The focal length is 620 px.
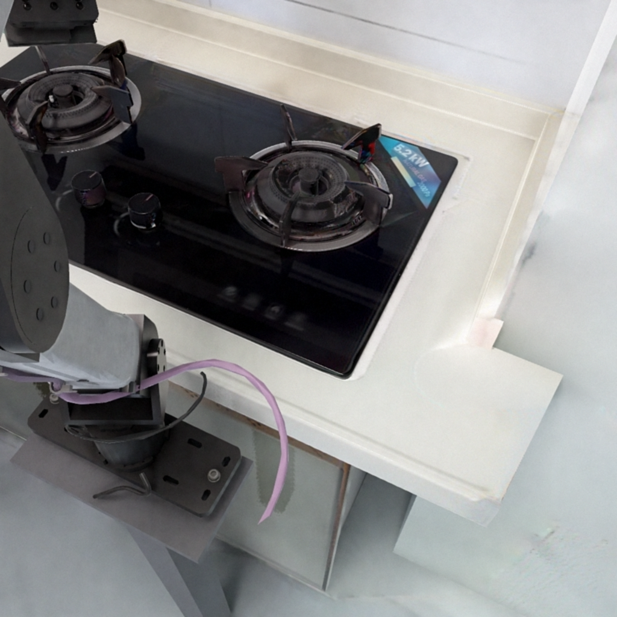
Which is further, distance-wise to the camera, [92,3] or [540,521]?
[540,521]

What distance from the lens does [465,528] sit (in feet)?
3.574

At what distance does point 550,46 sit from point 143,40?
663 mm

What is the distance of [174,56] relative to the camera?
1.046m

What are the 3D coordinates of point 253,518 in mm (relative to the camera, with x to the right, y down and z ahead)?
(-94, 363, 1076)

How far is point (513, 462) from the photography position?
2.055ft

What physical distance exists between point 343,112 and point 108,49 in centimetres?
36.6

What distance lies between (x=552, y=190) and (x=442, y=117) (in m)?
0.477

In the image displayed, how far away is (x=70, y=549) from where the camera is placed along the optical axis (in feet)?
4.327

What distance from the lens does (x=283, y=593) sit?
1.279 meters

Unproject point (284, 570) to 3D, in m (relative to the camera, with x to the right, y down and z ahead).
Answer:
(-0.049, 0.530, 1.257)

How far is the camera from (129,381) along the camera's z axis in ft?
1.505

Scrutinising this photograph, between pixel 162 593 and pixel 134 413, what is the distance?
91.7 cm

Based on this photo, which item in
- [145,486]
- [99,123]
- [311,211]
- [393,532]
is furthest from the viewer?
[393,532]

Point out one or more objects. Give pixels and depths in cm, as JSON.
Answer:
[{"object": "black knob", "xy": [90, 190], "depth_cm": 78.4}, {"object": "pan support", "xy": [232, 173], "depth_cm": 80.9}]

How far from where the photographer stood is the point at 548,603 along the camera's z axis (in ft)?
3.823

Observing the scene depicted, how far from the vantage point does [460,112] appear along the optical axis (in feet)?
3.169

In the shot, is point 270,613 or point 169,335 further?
point 270,613
